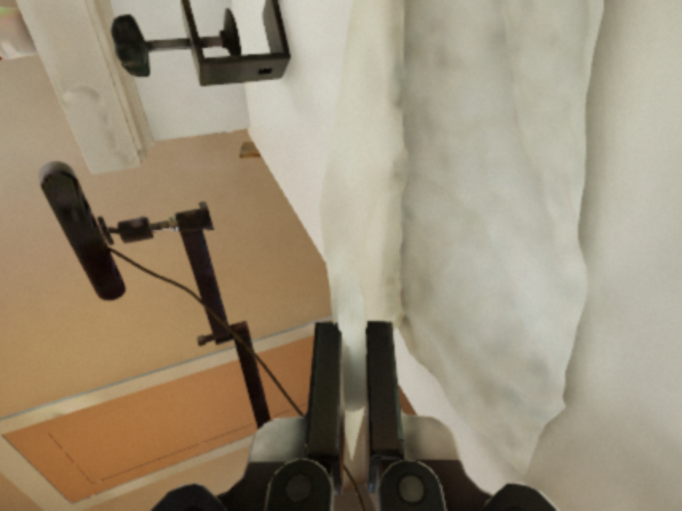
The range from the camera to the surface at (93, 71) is 0.479 metres.
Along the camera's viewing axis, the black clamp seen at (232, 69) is 0.327 metres out.
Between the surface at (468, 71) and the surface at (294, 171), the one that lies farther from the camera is the surface at (294, 171).
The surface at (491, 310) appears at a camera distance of 0.150 metres.
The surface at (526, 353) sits 0.135 metres from the camera.
